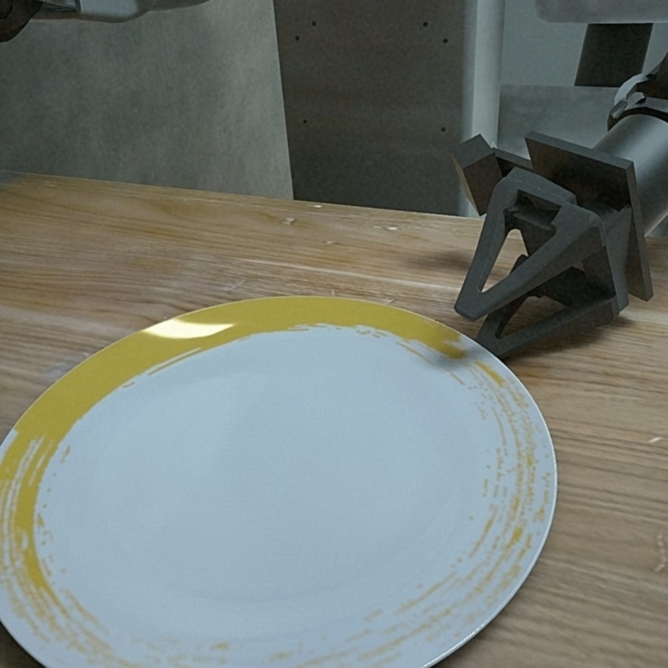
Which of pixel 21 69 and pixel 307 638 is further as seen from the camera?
pixel 21 69

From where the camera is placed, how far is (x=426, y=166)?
680 millimetres

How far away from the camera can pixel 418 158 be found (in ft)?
2.226

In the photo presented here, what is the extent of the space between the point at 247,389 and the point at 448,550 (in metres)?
0.153

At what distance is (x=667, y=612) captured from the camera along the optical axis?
0.274 meters

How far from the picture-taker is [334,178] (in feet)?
2.369

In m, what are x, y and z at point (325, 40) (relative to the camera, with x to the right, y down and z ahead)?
(-0.008, -0.262, 0.649)

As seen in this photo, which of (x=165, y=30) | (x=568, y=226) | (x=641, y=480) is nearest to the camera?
(x=641, y=480)

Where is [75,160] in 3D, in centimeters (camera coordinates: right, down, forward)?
(-39.4, -26.5, 111.0)

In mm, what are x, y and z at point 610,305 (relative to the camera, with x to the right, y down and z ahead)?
(153, -16, 400)

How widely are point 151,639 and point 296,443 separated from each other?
12.0 centimetres

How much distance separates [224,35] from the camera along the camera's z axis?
1.445m

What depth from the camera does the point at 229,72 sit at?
1479 millimetres

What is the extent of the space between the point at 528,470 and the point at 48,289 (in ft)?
1.183

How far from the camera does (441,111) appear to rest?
647 millimetres

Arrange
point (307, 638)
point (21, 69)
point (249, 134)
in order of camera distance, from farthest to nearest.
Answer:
1. point (249, 134)
2. point (21, 69)
3. point (307, 638)

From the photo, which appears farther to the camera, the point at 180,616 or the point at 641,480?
the point at 641,480

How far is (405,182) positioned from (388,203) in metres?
0.029

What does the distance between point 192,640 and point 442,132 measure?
20.12 inches

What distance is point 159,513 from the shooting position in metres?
0.329

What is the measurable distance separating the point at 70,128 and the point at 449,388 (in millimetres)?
908

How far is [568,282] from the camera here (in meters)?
0.417

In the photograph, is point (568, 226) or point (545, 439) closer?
point (545, 439)
